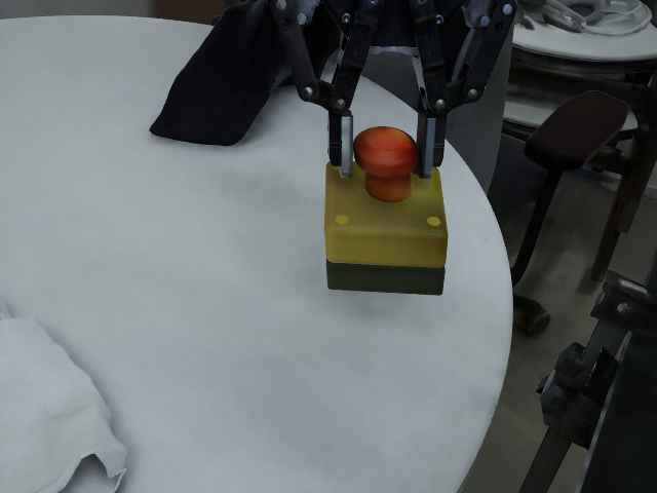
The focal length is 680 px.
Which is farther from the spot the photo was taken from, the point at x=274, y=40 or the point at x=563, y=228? point at x=563, y=228
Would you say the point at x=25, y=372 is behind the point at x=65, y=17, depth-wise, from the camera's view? nope
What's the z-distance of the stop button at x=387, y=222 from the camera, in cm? 39.8
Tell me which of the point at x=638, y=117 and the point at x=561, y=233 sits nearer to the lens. point at x=638, y=117
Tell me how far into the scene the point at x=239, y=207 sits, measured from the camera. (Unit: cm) 65.0
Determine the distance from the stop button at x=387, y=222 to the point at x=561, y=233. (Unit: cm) 154.1
